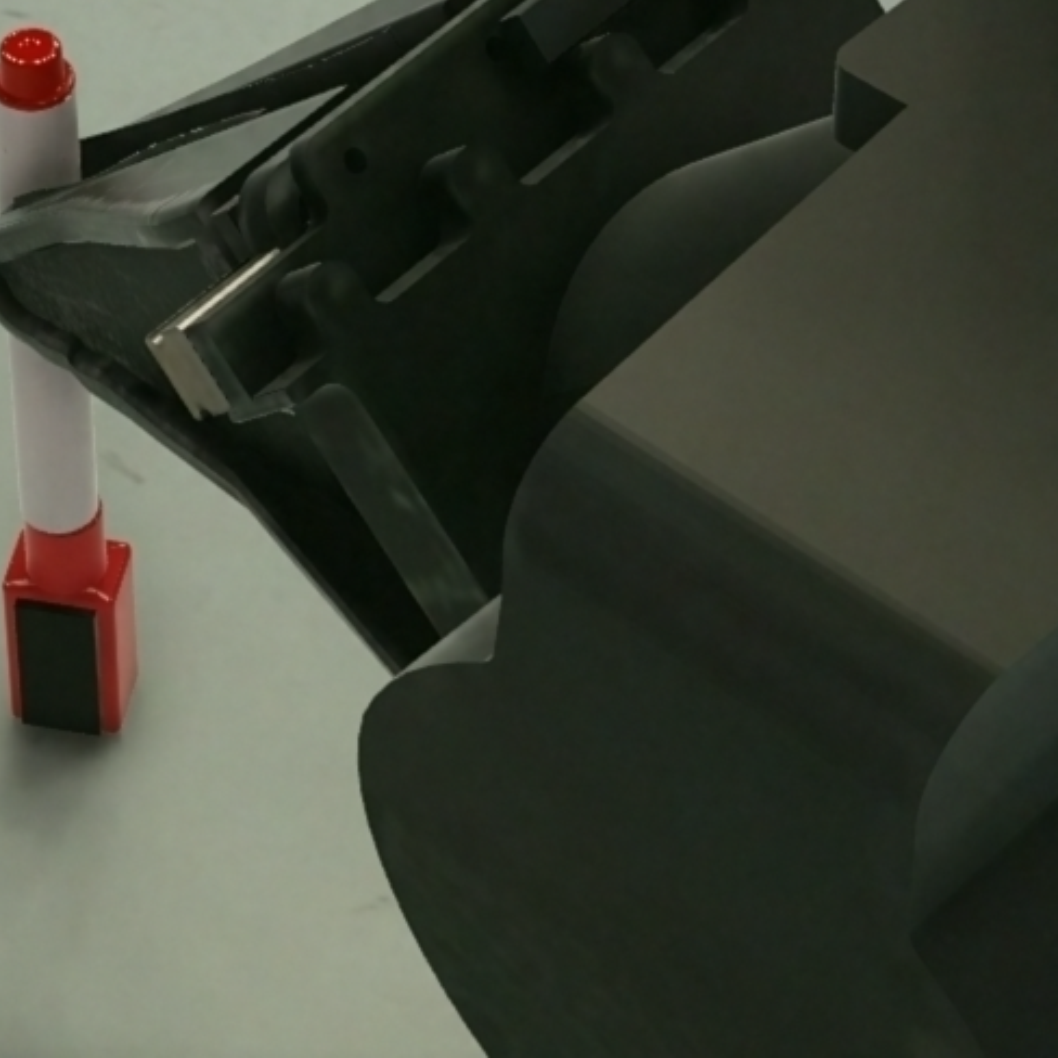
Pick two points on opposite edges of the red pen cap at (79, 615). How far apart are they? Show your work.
Real span ~ 1.6 cm
Endpoints: (4, 620), (133, 613)
Apparent span = sqrt((133 - 4)**2 + (620 - 613)**2) = 129 px
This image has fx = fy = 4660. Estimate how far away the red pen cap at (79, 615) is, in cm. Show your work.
Distance from the camera = focal length * real span / apparent span = 4660 * 1.6 / 129 = 57.8 cm
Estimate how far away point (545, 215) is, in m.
0.426
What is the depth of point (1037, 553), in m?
0.293
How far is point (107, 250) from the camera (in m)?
0.485
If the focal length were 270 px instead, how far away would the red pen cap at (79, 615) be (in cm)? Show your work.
Distance from the camera = focal length * real span / apparent span = 270 * 1.6 / 129 = 3.3 cm
